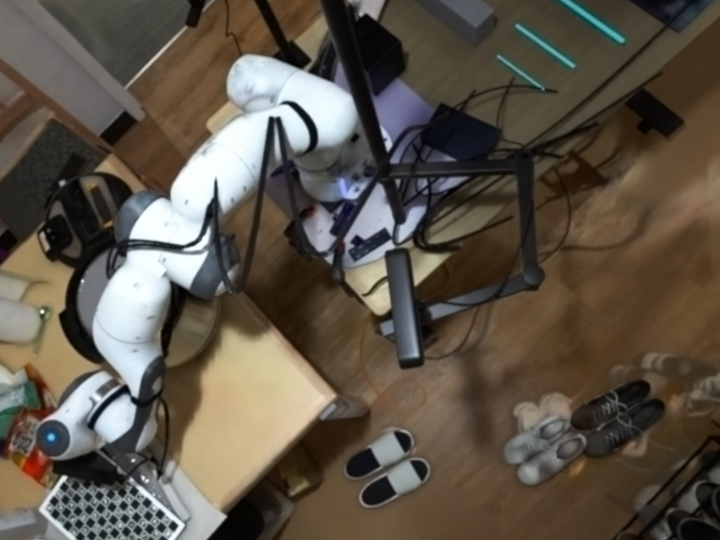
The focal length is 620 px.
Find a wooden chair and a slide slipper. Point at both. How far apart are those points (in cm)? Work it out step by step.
Wooden chair: at (24, 215), depth ≈ 205.5 cm
Slide slipper: at (392, 482), depth ≈ 199.1 cm
Gap across the image ≈ 149.5 cm
Depth gap = 205.5 − 199.1 = 6.4 cm
Distance = √(gap across the image² + depth gap²) = √(149.5² + 6.4²) = 149.6 cm
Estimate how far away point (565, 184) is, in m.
2.14
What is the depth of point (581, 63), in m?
1.38
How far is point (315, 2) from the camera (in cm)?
253.2
